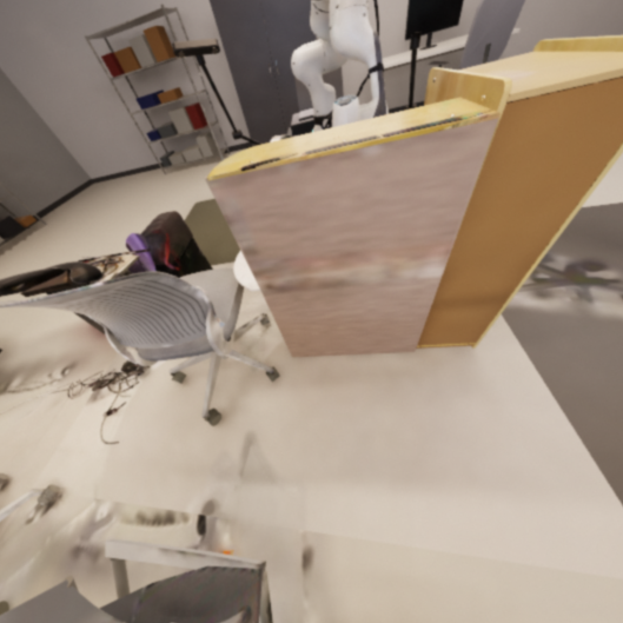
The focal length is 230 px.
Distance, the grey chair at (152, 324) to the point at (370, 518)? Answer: 100.1 centimetres
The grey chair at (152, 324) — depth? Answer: 72.6 centimetres
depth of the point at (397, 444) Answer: 102.2 centimetres
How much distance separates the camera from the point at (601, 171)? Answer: 55.3 centimetres
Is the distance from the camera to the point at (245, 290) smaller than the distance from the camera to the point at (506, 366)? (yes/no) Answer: no
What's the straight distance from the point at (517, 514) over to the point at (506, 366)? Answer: 52.2 centimetres
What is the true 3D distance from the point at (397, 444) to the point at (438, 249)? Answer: 77.2 centimetres
